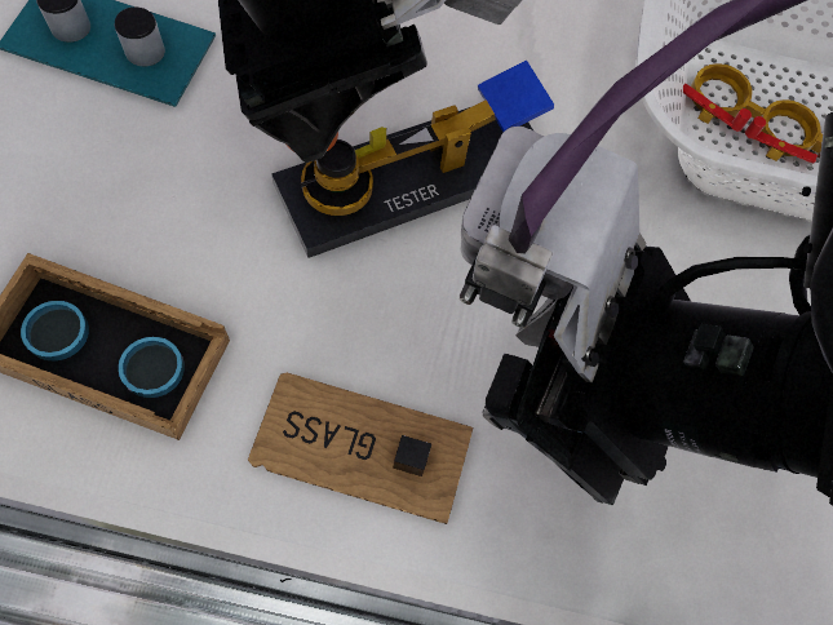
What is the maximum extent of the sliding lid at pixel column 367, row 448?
0.135 m
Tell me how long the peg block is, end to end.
0.146 m
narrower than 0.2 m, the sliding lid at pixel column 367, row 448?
Yes
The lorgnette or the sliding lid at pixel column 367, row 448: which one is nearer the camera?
The sliding lid
